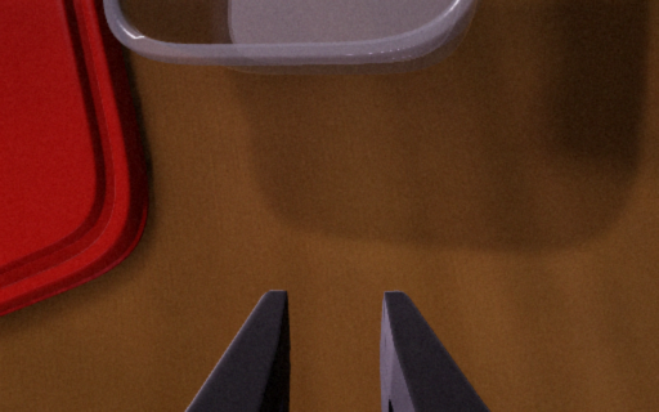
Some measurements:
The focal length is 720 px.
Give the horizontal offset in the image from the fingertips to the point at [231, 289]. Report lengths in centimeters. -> 3.3cm left
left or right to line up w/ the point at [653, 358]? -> right
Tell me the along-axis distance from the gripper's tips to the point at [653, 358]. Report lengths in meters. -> 0.056m
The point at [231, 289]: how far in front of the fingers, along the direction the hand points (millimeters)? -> 100mm
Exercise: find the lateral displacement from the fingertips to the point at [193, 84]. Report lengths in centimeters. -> 4.9cm left
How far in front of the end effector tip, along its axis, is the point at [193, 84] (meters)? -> 0.158m
